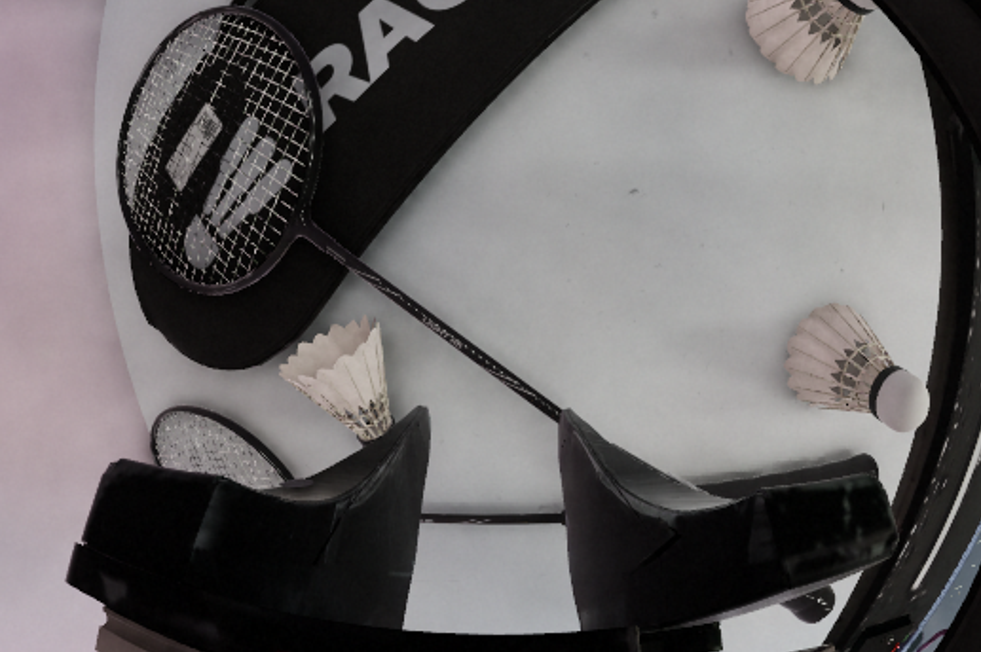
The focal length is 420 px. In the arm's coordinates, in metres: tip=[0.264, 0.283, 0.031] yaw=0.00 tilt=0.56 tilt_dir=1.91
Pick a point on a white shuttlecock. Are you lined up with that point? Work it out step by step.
White shuttlecock: at (359, 376)
Where the gripper would land: (532, 330)
Error right in the picture ≈ -0.084 m
Error up in the picture ≈ -0.019 m
Picture right, in the arm's axes = (cos(yaw), sin(yaw)) = (cos(0.00), sin(0.00)) = (1.000, 0.000)
Picture up, in the arm's axes = (-sin(yaw), cos(yaw)) = (0.000, 1.000)
Move = error right × picture right + error up × picture up = -0.084 × (1.000, 0.000) + (-0.019) × (0.000, 1.000) = (-0.084, -0.019) m
Target = tip + move = (0.264, 0.283) + (-0.084, -0.019) = (0.180, 0.264) m
Length of the move = √((-0.084)² + (-0.019)²) = 0.086 m
Lined up (within 0.02 m)? 0.086 ≥ 0.02, so no
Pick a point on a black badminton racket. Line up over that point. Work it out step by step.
Black badminton racket: at (300, 224)
Where the gripper would land: (532, 330)
Error right in the picture ≈ -0.122 m
Error up in the picture ≈ 0.062 m
Picture right, in the arm's axes = (cos(yaw), sin(yaw)) = (cos(0.00), sin(0.00)) = (1.000, 0.000)
Picture up, in the arm's axes = (-sin(yaw), cos(yaw)) = (0.000, 1.000)
Move = error right × picture right + error up × picture up = -0.122 × (1.000, 0.000) + 0.062 × (0.000, 1.000) = (-0.122, 0.062) m
Target = tip + move = (0.264, 0.283) + (-0.122, 0.062) = (0.142, 0.345) m
Length of the move = √((-0.122)² + 0.062²) = 0.137 m
Already lined up (within 0.02 m)? 0.137 ≥ 0.02, so no
